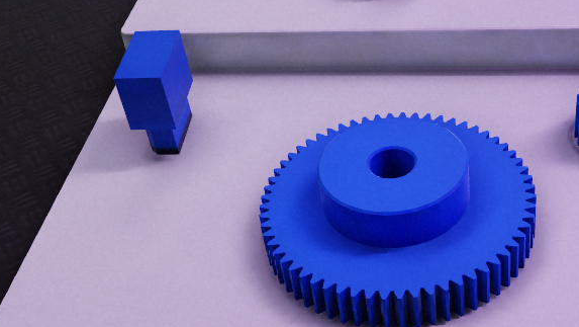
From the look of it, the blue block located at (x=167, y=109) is 24.8 centimeters from the camera.
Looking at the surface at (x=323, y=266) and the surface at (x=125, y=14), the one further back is the surface at (x=125, y=14).
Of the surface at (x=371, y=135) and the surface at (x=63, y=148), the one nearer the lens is the surface at (x=371, y=135).
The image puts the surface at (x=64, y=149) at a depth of 28.1 centimeters.
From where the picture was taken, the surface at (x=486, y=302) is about 20.7 centimeters away.
